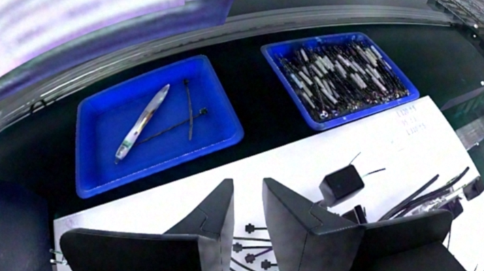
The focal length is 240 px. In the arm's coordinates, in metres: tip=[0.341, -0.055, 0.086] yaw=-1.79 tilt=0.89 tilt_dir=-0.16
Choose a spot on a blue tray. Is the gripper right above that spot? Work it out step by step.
Blue tray: at (106, 125)
Going straight down, the gripper lands at: (248, 235)
Offset right in the picture: about -0.209 m
Offset up in the picture: about 0.167 m
Picture right, in the arm's axes = (cos(yaw), sin(yaw)) = (cos(-1.79), sin(-1.79)) = (-0.217, -0.976)
Picture up, in the arm's axes = (-sin(yaw), cos(yaw)) = (0.976, -0.217)
Move = offset right * picture right + offset up * picture up = -0.209 * (-0.217, -0.976) + 0.167 * (0.976, -0.217) = (0.208, 0.168) m
Goal = tip + move = (0.341, -0.055) + (0.208, 0.168) = (0.549, 0.113) m
Distance to move = sqrt(0.208^2 + 0.168^2) = 0.267 m
Lined up (within 0.02 m)? 0.267 >= 0.02, so no
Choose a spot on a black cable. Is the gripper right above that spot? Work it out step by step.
Black cable: at (412, 204)
Going straight down, the gripper lands at: (248, 235)
Offset right in the picture: about 0.148 m
Offset up in the picture: about -0.002 m
Picture right, in the arm's axes = (cos(yaw), sin(yaw)) = (cos(-1.79), sin(-1.79)) = (-0.217, -0.976)
Picture up, in the arm's axes = (-sin(yaw), cos(yaw)) = (0.976, -0.217)
Move = offset right * picture right + offset up * picture up = 0.148 * (-0.217, -0.976) + (-0.002) * (0.976, -0.217) = (-0.034, -0.144) m
Goal = tip + move = (0.341, -0.055) + (-0.034, -0.144) = (0.307, -0.199) m
Distance to move = sqrt((-0.034)^2 + (-0.144)^2) = 0.148 m
Lined up (within 0.02 m)? 0.148 >= 0.02, so no
